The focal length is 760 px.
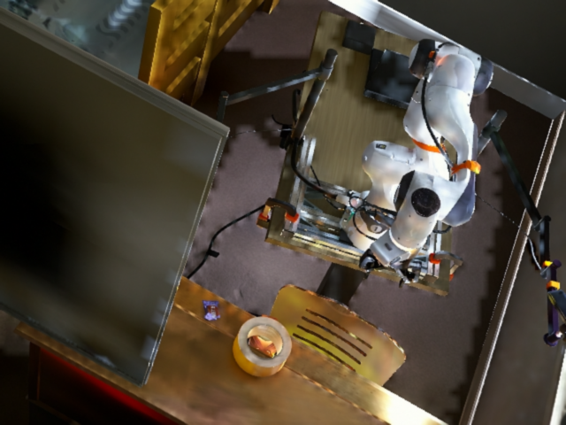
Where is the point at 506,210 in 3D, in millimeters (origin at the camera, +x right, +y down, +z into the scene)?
(1098, -11, 3739)

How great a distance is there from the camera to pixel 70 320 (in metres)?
1.35

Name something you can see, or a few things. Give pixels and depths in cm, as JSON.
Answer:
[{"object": "purple snack wrapper", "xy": [214, 315], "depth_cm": 211.9}]

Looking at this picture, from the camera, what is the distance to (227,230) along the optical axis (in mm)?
3217

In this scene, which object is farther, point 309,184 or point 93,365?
point 309,184

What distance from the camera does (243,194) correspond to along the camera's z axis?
3.35m

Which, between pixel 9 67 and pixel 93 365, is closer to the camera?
pixel 9 67

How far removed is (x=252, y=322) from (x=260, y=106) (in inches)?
86.89

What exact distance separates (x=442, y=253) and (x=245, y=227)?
1.08 m

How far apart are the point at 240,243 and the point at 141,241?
6.911 ft

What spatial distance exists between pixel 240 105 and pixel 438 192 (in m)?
2.04

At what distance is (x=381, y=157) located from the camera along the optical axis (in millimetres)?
2119

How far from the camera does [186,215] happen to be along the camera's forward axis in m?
1.01

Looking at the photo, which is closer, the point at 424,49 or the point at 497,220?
the point at 424,49

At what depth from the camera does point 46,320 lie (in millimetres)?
1382

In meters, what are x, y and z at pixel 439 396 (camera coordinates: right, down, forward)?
(0.622, 0.731, 3.030)

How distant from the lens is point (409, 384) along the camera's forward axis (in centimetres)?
302.3

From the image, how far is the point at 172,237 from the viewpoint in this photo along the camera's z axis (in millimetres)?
1055
